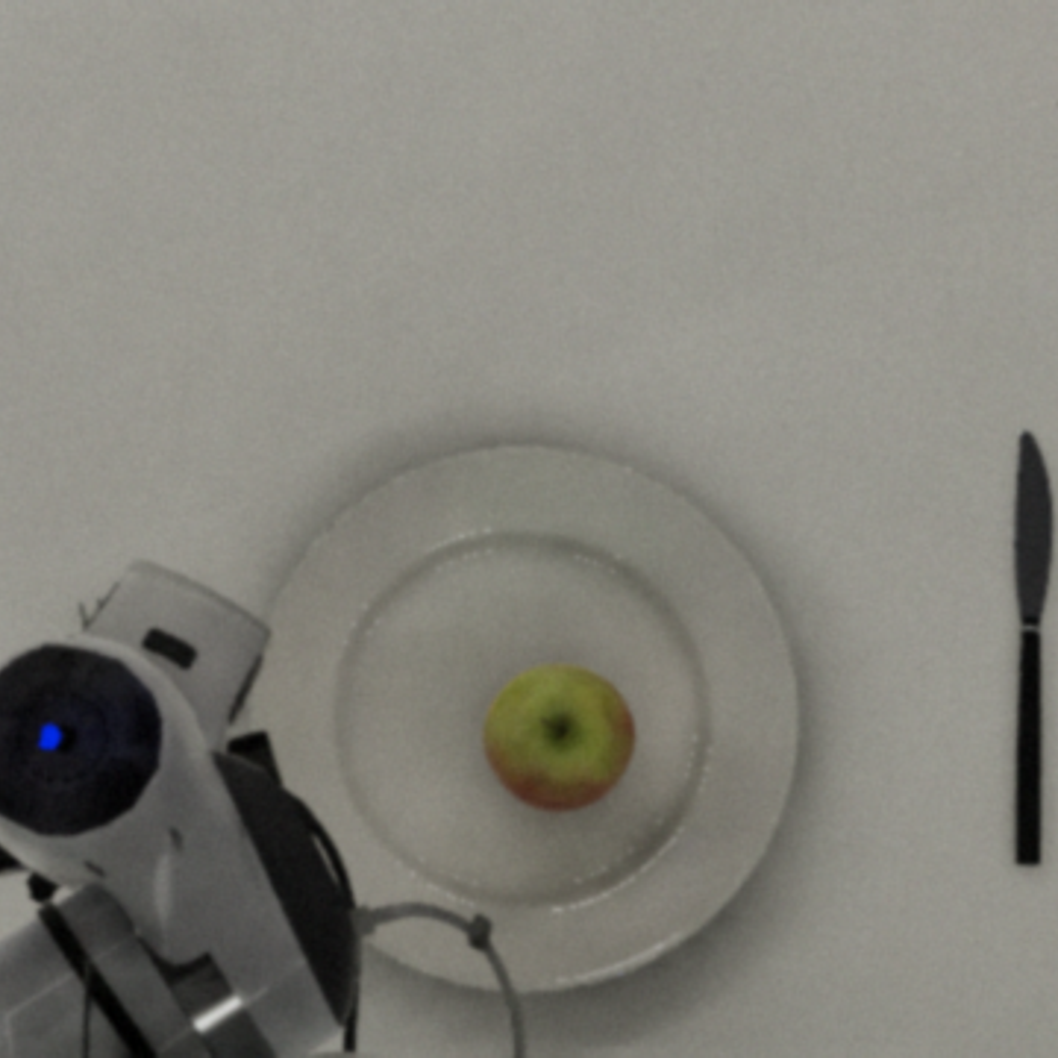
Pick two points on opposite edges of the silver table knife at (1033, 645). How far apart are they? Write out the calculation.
True size: about 20.4 cm
Edge pixels: (1033, 434), (1033, 866)
Size in the image = 866 - 434 = 432 px
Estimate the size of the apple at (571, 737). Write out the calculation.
True size: about 6.9 cm
Edge pixels: (482, 737), (634, 737)
Size in the image = 634 - 482 = 152 px
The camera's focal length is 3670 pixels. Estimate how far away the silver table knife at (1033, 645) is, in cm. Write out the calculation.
Distance = focal length * true size / size in the image = 3670 * 20.4 / 432 = 173.3 cm
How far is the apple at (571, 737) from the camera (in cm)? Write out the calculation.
Distance = focal length * true size / size in the image = 3670 * 6.9 / 152 = 166.6 cm
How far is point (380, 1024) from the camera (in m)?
1.716
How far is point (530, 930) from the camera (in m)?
1.695
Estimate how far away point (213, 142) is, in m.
1.792
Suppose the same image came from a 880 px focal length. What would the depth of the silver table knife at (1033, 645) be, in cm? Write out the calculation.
Distance = focal length * true size / size in the image = 880 * 20.4 / 432 = 41.6 cm
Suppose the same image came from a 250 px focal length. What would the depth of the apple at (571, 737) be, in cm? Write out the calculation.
Distance = focal length * true size / size in the image = 250 * 6.9 / 152 = 11.3 cm
